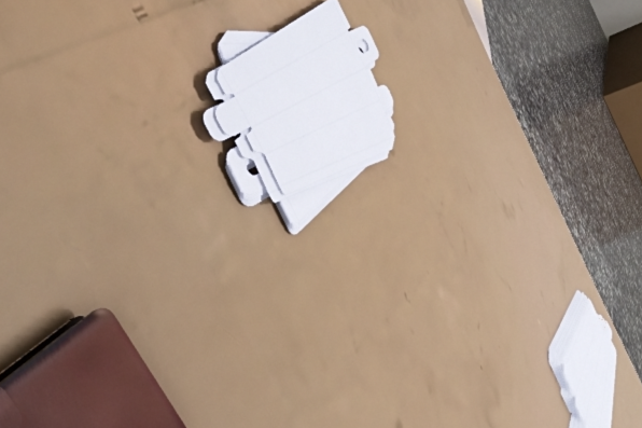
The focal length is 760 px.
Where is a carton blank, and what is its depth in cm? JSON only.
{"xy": [299, 67], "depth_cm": 57.7}
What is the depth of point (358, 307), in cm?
57.0
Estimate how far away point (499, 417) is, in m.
0.71
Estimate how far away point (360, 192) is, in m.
0.62
